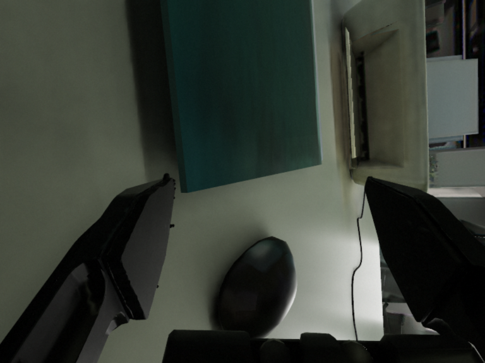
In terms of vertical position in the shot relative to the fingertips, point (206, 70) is further up.
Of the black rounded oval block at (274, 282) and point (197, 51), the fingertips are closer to point (197, 51).
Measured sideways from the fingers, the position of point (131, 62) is 2.7 inches to the left.
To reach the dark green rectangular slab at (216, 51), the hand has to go left.
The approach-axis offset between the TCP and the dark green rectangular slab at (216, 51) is 3.3 inches.
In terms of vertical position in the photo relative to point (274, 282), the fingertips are further up.
